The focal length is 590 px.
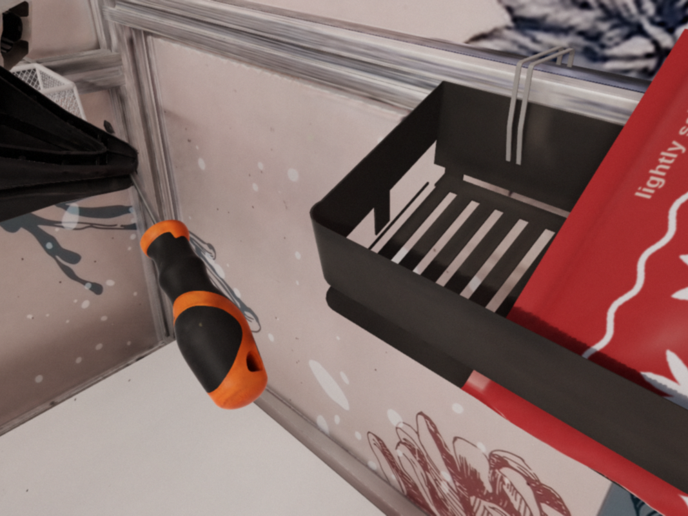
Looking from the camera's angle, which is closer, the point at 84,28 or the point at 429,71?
the point at 429,71

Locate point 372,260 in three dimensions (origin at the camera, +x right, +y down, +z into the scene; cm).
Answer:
(1.2, 0.1, 25.2)

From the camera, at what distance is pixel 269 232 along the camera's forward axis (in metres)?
0.606

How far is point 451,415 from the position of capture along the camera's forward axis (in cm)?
52.3

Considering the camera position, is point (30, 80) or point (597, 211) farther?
point (30, 80)

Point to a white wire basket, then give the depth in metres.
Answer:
(39, 68), 0.524 metres

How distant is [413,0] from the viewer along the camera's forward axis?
0.388 metres

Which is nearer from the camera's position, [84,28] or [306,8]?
[306,8]

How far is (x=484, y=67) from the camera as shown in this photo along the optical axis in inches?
12.37

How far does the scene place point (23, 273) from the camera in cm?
64.3

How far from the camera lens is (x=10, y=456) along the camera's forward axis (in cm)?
60.3

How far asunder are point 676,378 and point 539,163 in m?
0.133

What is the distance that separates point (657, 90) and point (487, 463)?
35.8 centimetres

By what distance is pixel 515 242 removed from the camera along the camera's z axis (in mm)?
302

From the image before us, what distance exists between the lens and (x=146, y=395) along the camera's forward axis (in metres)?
0.678

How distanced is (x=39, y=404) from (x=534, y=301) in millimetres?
675

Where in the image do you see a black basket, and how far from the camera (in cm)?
(472,145), 32.5 cm

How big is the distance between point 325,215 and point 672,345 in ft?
0.514

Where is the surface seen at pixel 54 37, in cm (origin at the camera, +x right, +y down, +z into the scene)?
(-28.4, -21.6, 57.1)
